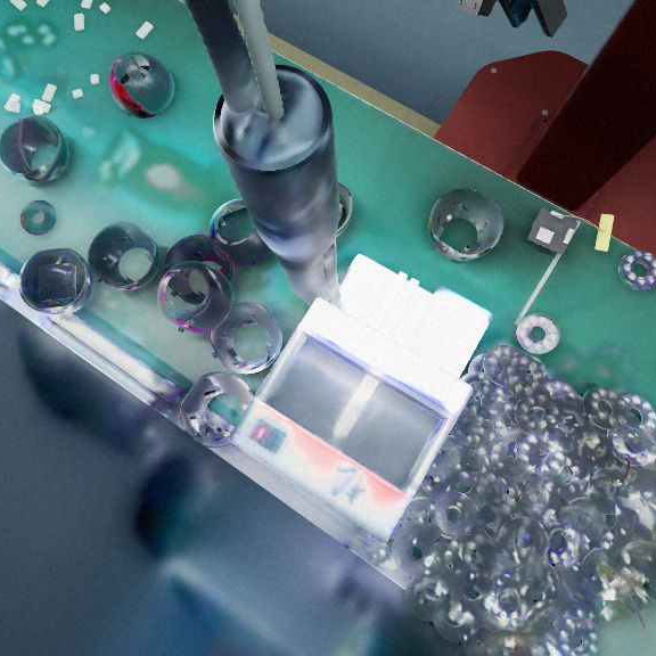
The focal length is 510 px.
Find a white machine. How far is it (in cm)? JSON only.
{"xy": [391, 415], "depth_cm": 38.3}
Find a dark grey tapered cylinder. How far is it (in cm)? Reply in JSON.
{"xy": [281, 112], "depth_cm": 17.8}
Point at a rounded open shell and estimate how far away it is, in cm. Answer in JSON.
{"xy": [32, 136], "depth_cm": 58.6}
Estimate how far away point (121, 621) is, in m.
0.500
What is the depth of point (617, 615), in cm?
44.9
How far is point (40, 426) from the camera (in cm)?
54.2
